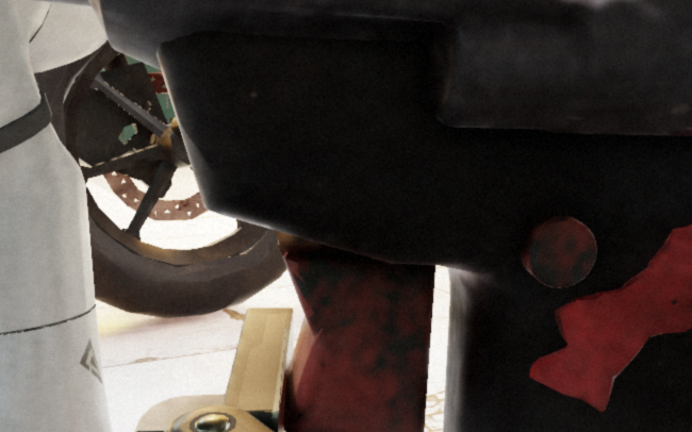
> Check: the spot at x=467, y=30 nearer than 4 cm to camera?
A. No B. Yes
A. No
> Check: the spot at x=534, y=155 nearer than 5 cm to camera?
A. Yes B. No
B. No
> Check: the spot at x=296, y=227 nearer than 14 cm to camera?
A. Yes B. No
A. Yes
